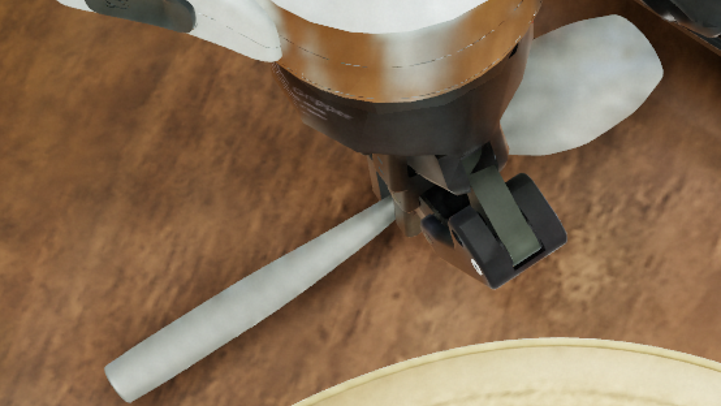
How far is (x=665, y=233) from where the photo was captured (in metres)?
1.040

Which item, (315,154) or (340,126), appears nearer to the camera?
(340,126)

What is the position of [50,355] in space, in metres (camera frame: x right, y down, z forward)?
(-0.097, 0.048, 1.028)

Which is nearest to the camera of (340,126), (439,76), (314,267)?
(439,76)

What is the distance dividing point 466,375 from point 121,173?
307 millimetres

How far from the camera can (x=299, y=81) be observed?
34.59 inches

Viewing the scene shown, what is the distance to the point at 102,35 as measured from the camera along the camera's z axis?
1072mm

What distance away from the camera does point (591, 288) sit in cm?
103.3

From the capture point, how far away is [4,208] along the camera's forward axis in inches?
41.28

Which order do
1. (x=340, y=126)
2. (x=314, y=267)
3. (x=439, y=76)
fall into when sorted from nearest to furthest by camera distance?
(x=439, y=76)
(x=340, y=126)
(x=314, y=267)

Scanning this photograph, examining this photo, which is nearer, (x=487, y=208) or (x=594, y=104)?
(x=487, y=208)

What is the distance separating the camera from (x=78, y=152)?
1.056 meters

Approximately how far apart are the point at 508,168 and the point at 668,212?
0.053 m

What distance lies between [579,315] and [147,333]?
0.136m

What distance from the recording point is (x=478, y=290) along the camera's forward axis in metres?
1.034

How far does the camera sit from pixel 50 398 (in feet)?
3.355

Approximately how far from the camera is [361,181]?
1049 mm

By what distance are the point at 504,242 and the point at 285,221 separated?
135 millimetres

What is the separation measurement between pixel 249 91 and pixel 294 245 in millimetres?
56

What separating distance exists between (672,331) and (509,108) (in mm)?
87

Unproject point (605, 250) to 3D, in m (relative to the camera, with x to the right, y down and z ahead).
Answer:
(0.078, 0.015, 1.038)

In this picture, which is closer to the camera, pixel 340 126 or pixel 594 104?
pixel 340 126

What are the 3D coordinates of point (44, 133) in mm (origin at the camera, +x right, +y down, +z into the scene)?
(-102, -22, 1059)
